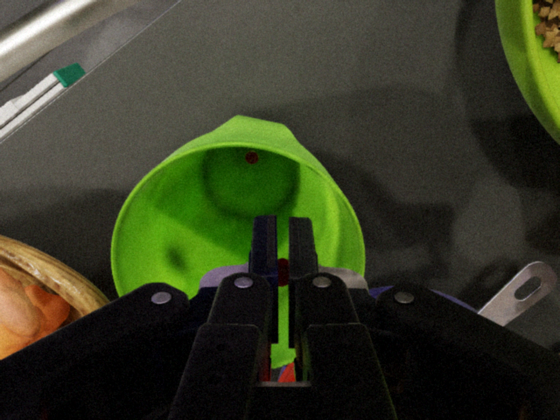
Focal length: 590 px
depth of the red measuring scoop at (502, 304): 27.1 cm
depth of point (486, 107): 29.5 cm
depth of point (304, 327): 11.9 cm
